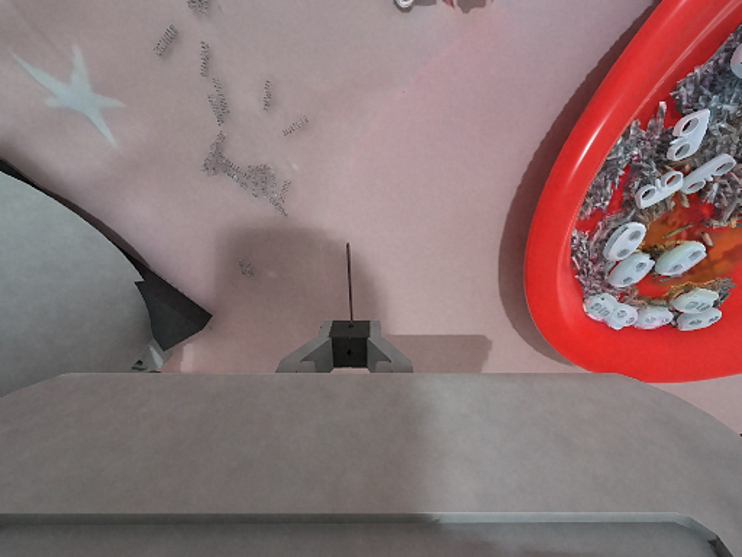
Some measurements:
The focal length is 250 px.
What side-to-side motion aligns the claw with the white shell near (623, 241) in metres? right: 0.142 metres
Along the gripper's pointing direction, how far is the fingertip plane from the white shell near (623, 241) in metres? 0.016 metres
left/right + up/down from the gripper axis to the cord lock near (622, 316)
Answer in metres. right: 0.178 metres / down: 0.012 metres
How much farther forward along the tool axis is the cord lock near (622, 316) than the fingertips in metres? 0.032 metres
